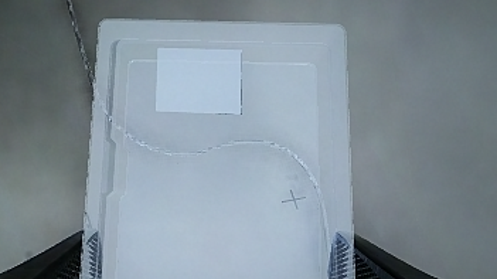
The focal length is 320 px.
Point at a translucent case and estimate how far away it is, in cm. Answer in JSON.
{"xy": [265, 142], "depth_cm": 11.1}
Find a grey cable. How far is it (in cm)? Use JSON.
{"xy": [71, 12], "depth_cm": 17.4}
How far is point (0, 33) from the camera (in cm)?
17.4
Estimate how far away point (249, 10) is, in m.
0.18
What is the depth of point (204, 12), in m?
0.18
